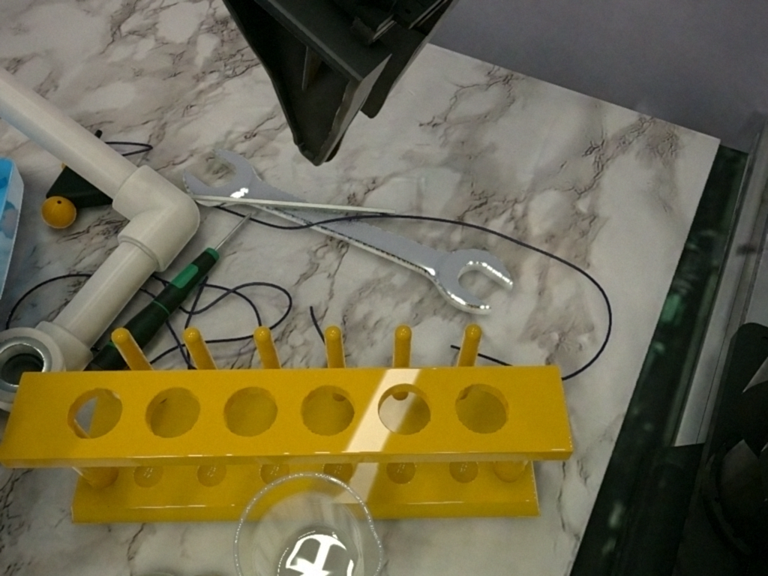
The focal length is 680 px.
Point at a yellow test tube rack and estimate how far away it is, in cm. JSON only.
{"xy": [519, 417], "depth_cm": 27.9}
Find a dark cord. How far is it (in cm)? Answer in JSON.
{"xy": [355, 217], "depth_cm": 44.2}
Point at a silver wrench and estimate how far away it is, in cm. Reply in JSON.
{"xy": [454, 266], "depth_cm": 42.2}
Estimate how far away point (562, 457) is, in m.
0.276
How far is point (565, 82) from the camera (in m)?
0.576
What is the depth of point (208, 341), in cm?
39.4
